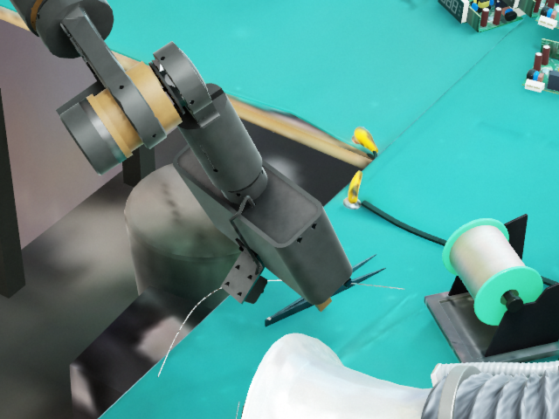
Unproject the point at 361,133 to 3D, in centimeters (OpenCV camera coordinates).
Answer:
(8.0, -7.5, 149.3)

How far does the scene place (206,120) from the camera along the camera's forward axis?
108.2cm

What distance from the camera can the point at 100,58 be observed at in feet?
3.516

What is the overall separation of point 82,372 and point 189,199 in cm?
32.7

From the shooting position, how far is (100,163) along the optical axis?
1049 millimetres

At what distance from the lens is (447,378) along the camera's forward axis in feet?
3.175

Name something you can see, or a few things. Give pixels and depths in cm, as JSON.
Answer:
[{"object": "solder wire spool", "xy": [483, 241], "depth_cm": 123.1}, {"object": "dark tweezers", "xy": [287, 312], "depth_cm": 128.2}, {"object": "yellow tapered handle", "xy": [365, 135], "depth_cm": 149.0}]

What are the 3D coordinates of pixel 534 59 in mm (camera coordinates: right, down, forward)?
(263, -154, 1576)

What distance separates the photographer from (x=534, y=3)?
5.397 feet

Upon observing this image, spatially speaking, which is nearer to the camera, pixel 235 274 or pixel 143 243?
pixel 235 274

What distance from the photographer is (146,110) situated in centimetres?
104.1

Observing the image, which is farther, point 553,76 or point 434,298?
point 553,76

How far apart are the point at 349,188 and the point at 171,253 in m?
0.754

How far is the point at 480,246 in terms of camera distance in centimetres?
122.8

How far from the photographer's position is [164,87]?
1068 mm

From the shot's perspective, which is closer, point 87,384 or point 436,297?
point 436,297

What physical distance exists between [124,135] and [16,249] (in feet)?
4.518

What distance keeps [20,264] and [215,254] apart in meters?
0.430
